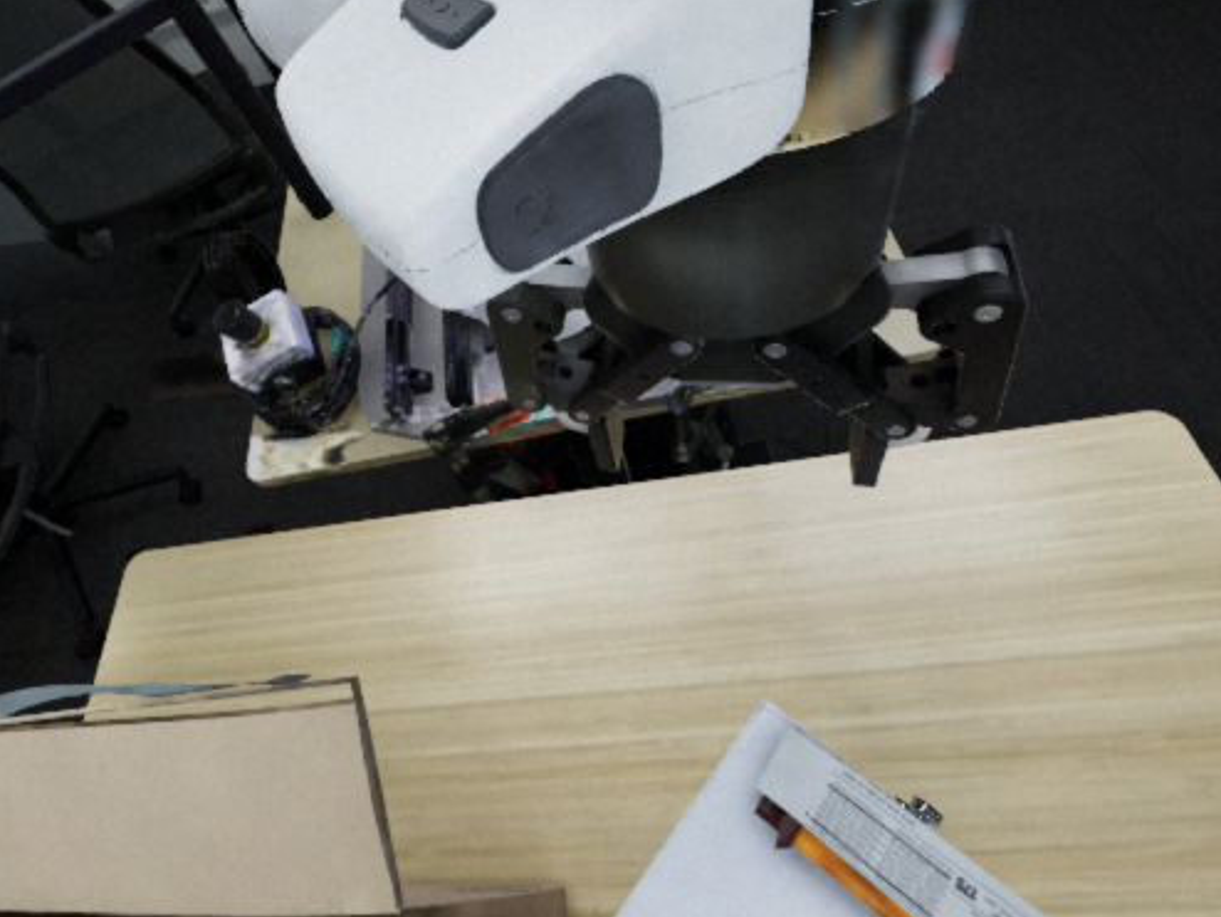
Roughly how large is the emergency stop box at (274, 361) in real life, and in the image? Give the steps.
Physical span ≈ 10.8 cm
Endpoints: (257, 299), (285, 400)
Apparent span = √((285 - 257)² + (400 - 299)²) = 105 px
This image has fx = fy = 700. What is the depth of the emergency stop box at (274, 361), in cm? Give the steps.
Distance from the camera = focal length · physical span / apparent span = 700 · 10.8 / 105 = 72.0 cm
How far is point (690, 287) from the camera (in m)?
0.154
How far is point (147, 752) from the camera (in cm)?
24.8
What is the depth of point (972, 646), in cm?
47.9
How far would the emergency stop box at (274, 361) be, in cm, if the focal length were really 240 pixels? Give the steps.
Distance from the camera = focal length · physical span / apparent span = 240 · 10.8 / 105 = 24.7 cm
